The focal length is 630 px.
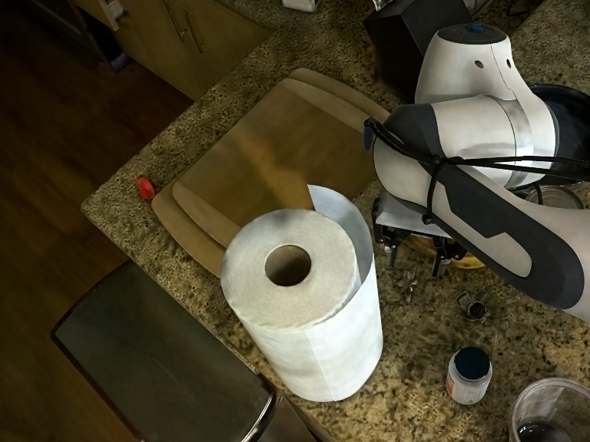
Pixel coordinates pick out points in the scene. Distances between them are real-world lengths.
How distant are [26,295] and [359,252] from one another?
171.2cm

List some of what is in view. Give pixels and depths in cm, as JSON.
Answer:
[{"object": "white paper towel roll", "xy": [325, 295], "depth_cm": 61.7}]

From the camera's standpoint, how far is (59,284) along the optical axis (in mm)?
2138

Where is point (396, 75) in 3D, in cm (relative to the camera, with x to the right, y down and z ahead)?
(18.9, -27.1, 116.8)

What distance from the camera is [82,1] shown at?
7.039ft

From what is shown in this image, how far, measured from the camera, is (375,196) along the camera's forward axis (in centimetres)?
99.0

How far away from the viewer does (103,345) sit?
1.275 meters

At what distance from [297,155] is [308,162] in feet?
0.087

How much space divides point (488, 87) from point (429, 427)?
1.458ft

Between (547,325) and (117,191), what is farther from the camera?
(117,191)

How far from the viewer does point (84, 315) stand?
131.8 centimetres

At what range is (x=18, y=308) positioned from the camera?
83.33 inches

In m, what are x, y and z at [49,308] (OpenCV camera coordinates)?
(-0.821, 0.294, 2.097)

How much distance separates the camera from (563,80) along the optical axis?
104.2cm

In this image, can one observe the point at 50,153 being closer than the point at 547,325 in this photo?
No

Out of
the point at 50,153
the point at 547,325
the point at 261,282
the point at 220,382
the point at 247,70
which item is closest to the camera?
the point at 261,282

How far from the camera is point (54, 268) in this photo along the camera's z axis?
2174 mm

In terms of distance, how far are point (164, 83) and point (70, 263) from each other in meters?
0.826
